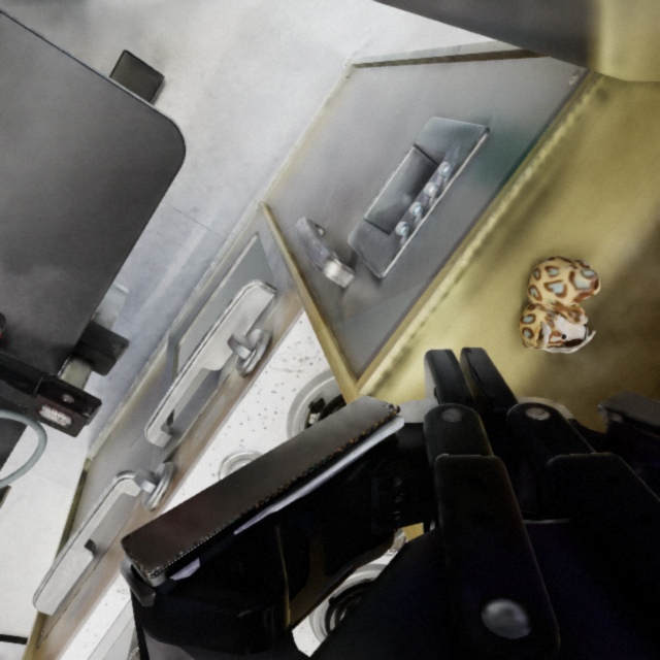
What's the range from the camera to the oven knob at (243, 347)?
59.8 cm.
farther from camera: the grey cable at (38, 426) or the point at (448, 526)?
The grey cable at (38, 426).
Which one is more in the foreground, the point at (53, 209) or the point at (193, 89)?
The point at (53, 209).
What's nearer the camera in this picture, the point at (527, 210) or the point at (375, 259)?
The point at (527, 210).
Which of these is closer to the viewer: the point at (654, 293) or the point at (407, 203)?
The point at (654, 293).
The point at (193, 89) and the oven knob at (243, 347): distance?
58.2 cm.
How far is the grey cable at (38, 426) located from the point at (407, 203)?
36.6 cm.
